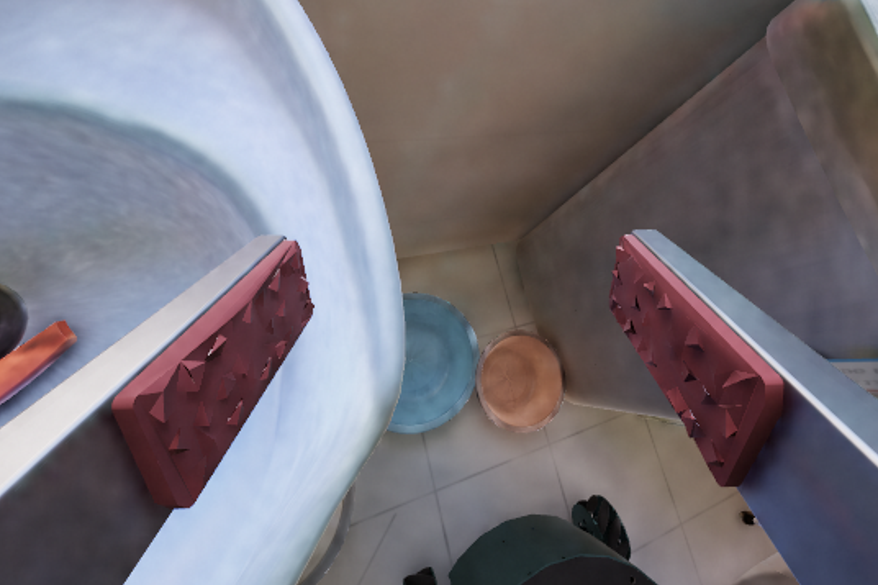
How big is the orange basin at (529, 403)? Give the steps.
Actual size ≈ 22.9 cm
Edges: (520, 329), (520, 432)
Size in the image = 432 - 329 = 103 px
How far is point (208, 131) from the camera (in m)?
0.199
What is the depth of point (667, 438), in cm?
107.4
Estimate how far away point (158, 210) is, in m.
0.246
